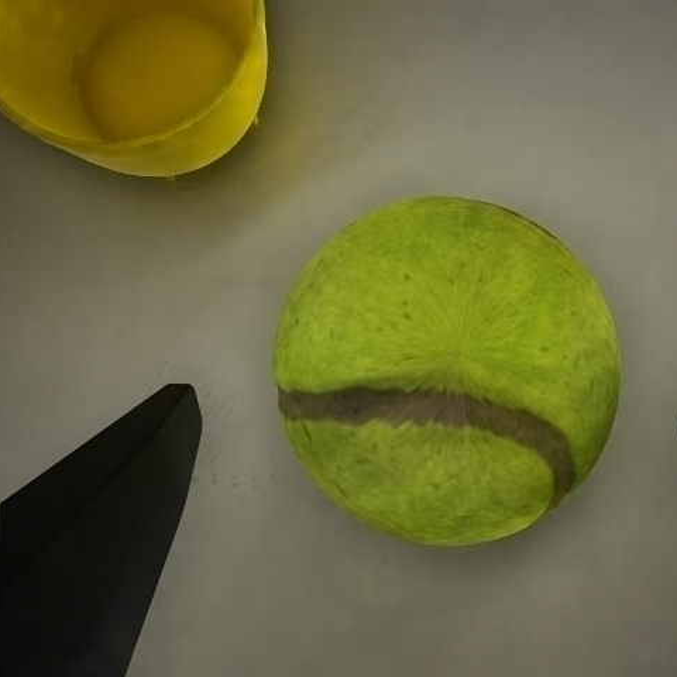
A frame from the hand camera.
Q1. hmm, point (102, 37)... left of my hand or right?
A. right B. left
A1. B. left

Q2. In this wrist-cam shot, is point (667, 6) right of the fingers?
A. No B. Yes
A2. B. Yes

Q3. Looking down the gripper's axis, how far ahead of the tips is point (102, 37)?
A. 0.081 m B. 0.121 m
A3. A. 0.081 m

